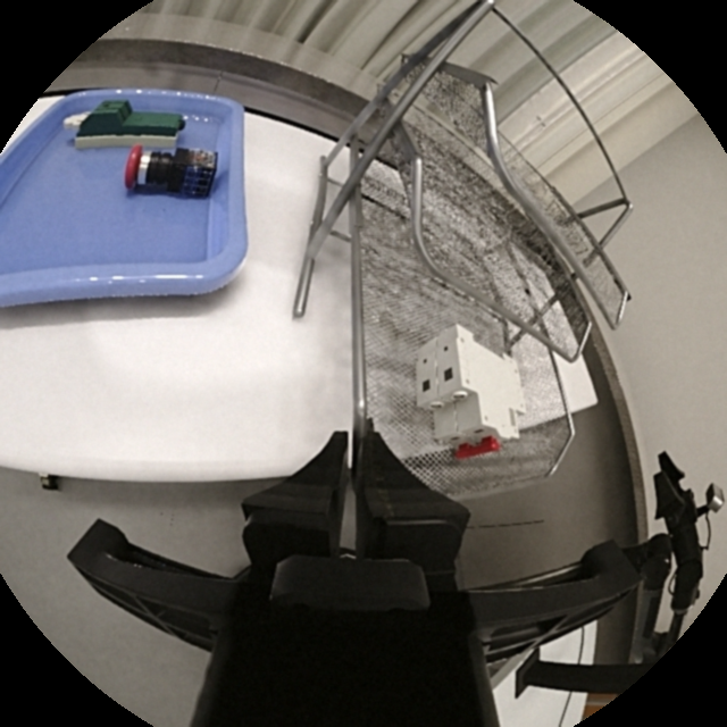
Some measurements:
Give the 3D distance separating the silver mesh rack at pixel (410, 149) and the white circuit breaker at pixel (452, 377). ~126 millimeters.
Give the 3D distance separating point (275, 278) and the green electrical component at pixel (161, 124). ~220 millimeters.
Give the 3D distance separating point (407, 50) and point (343, 119). ~665 millimeters.
Give the 3D distance separating point (43, 314) and point (352, 651). ~221 millimeters.
